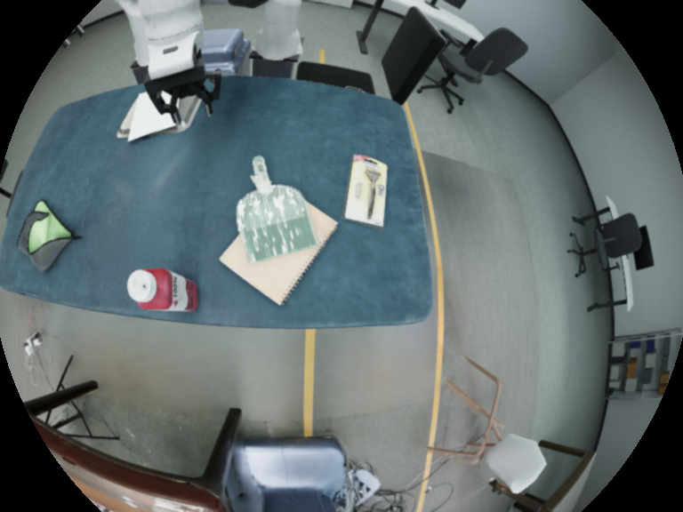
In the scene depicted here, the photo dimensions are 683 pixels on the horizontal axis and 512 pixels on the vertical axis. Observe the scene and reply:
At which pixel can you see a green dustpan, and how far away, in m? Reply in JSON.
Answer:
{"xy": [277, 227], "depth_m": 0.452}

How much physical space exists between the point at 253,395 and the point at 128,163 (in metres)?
1.119

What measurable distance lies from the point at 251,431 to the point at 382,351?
84.6 cm

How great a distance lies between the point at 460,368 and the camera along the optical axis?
1.363 metres

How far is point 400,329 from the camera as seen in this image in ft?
4.306

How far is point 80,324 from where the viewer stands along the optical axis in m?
0.775

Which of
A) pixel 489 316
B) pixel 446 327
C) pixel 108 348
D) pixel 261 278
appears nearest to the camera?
pixel 261 278

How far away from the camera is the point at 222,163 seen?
48.5 centimetres

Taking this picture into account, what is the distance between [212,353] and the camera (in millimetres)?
1014

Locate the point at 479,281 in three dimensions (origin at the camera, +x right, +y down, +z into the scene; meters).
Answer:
(1.011, 0.185, 1.564)

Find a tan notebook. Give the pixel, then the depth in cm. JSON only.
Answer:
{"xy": [262, 276], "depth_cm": 44.4}

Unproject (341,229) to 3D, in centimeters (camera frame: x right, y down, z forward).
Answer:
(0.1, -5.7, 52.6)

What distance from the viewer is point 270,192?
44.9 centimetres

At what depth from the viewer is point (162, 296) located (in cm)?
26.4

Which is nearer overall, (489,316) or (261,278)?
(261,278)

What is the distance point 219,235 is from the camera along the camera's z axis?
0.450 m

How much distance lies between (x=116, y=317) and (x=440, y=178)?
233.8 centimetres

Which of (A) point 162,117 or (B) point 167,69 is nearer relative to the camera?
(B) point 167,69

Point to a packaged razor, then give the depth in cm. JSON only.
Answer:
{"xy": [364, 195], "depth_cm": 55.7}

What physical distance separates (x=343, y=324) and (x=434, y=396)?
1.235m
